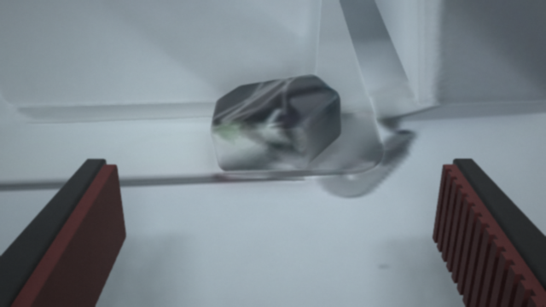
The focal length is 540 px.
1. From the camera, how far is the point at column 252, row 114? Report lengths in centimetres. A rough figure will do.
18 centimeters.
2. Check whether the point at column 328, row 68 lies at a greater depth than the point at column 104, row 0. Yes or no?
Yes.
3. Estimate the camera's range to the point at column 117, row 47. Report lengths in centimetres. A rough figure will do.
19 centimeters.
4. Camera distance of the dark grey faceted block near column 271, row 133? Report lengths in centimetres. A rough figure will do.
18 centimeters.
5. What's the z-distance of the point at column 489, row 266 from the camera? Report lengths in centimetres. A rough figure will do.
10 centimeters.
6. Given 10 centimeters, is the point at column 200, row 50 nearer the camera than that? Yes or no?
No.
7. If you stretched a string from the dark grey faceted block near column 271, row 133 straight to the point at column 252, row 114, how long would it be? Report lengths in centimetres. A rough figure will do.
1 centimeter.
